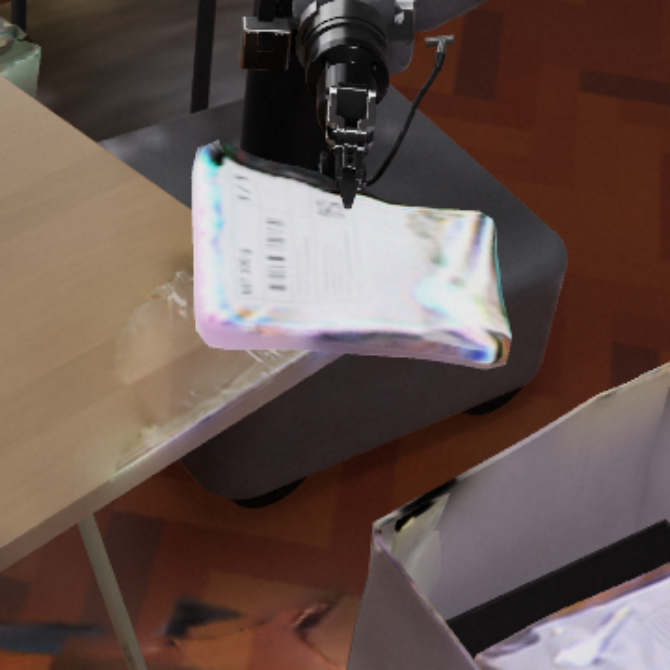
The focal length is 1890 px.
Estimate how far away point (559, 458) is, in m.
1.816
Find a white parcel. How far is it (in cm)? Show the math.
Position in the image: (268, 246)
Edges: (193, 242), (498, 265)
Size in the image = sqrt((498 - 193)^2 + (265 - 242)^2) = 306 px
True size: about 23.0 cm
Distance from the camera = focal length * true size / size in the image = 1890 * 23.0 / 306 = 142.1 cm
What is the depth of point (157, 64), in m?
2.888
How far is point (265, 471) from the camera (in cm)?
221.3
